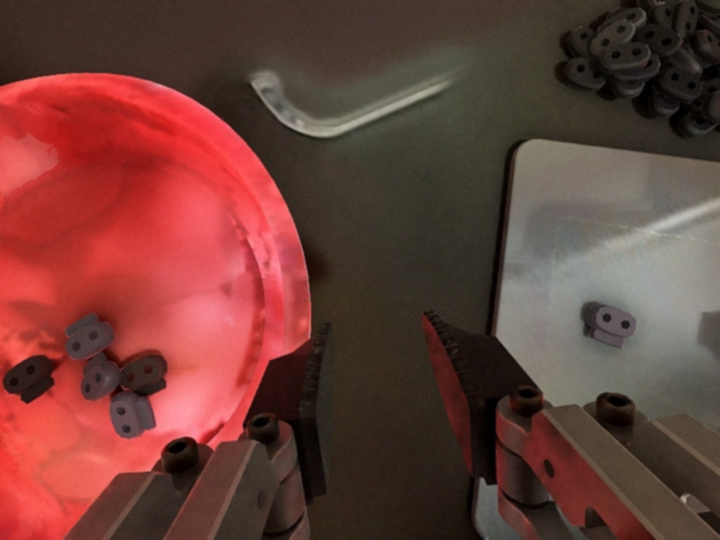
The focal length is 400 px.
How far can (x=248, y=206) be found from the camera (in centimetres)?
19.4

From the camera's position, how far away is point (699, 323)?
196mm

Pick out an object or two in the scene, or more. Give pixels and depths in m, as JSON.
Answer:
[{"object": "cord lock", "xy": [97, 334], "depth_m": 0.193}]

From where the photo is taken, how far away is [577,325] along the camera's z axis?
0.645 feet

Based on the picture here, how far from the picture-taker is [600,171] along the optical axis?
20.6 centimetres

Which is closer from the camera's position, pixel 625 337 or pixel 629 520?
pixel 629 520

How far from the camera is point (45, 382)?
0.187m

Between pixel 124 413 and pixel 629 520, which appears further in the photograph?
pixel 124 413

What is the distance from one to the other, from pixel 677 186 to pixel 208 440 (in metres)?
0.264

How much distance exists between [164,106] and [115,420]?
5.60 inches

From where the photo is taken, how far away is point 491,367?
8.7cm

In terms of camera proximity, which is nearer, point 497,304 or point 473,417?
point 473,417

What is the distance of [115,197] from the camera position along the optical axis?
20.5 centimetres

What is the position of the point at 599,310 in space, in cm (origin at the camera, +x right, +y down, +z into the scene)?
(11.4, 1.9, 19.1)

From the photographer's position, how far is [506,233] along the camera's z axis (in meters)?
0.204

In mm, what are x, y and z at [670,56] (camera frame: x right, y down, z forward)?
(157, -108, 202)

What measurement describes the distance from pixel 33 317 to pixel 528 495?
22.9 centimetres

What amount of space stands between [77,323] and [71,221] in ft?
0.174
